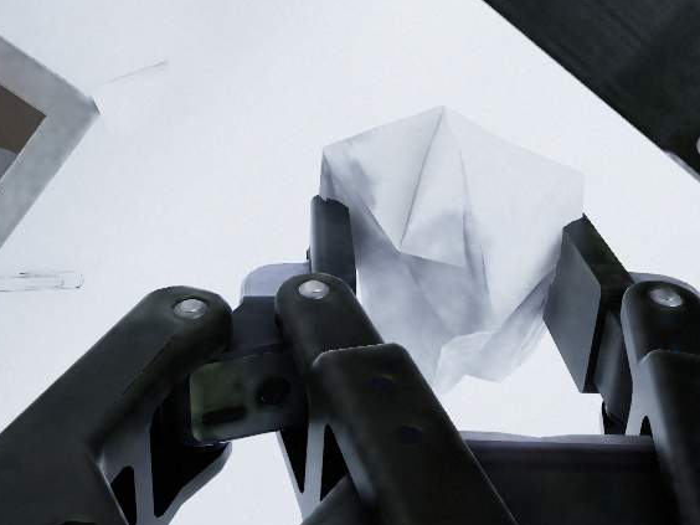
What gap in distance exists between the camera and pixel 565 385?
0.433m

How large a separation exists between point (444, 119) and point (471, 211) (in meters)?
0.023

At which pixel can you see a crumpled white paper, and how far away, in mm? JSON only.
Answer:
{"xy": [471, 251], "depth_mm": 139}

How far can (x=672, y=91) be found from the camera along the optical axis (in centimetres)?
126.5

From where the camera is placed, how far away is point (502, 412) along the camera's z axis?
1.438 feet

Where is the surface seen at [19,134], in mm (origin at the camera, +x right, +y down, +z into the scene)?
(-346, -134, 824)

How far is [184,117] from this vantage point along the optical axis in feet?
1.130

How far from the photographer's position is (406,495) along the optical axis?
8.2cm

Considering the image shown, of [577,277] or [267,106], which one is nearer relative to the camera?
[577,277]

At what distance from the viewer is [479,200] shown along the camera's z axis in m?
0.135

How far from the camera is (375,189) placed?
0.480 feet

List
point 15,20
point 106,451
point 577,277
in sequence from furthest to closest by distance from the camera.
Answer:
point 15,20
point 577,277
point 106,451

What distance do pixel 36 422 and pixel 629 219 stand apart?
340mm

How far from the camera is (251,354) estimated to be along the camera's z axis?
0.119 metres

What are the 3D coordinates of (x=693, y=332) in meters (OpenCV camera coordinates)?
(0.048, 0.009, 0.120)

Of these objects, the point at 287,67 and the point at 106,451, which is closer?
the point at 106,451

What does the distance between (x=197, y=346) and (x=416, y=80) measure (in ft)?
0.835

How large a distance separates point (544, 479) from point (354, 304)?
38 mm
